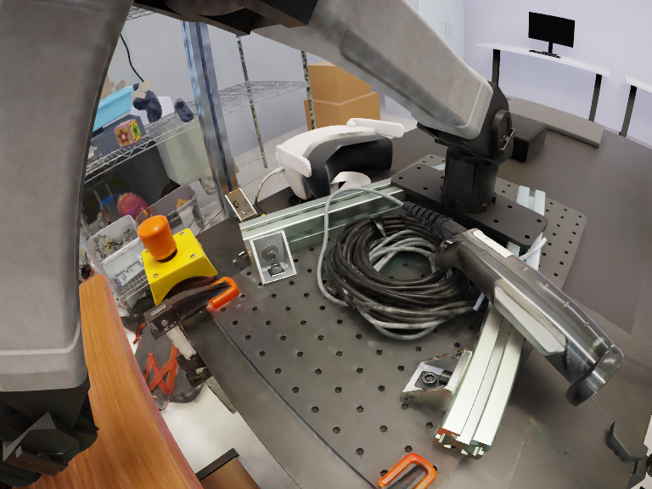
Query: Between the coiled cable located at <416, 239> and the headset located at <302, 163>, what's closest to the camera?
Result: Pretty sure it's the coiled cable.
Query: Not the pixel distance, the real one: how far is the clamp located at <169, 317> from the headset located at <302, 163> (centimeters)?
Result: Close to 24.5 centimetres.
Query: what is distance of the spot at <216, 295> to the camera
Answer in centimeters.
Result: About 33.5 centimetres.
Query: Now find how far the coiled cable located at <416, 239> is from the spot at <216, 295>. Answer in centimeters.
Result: Straight line: 22.9 centimetres.
